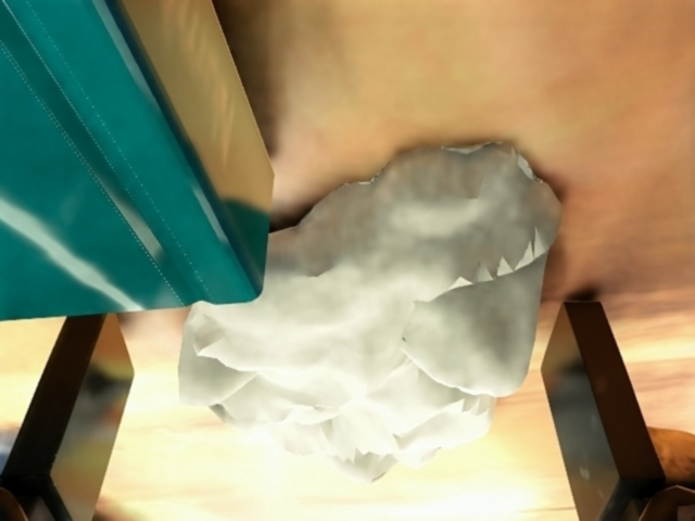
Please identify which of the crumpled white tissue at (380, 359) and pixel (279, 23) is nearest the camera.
Pixel (279, 23)
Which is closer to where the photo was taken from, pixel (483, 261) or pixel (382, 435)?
Pixel (483, 261)
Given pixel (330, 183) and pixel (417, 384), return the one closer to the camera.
Pixel (330, 183)
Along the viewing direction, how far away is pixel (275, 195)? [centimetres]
10.2 cm
